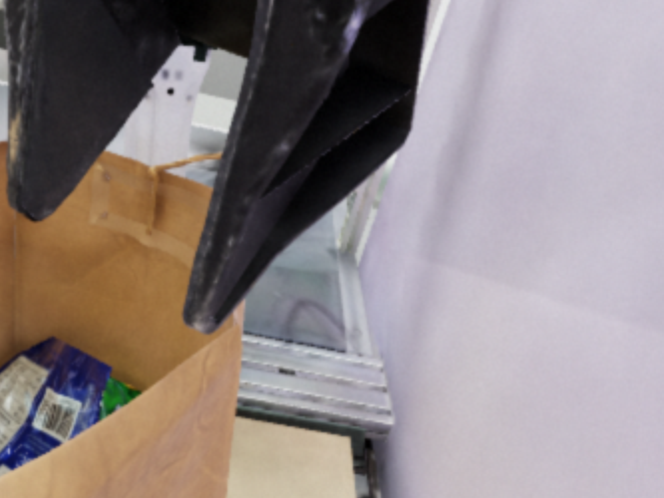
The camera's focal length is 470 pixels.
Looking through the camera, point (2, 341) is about 33 cm away.
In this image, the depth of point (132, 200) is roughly 28 cm.
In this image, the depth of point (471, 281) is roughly 43 cm.
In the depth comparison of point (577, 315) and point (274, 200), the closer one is point (274, 200).
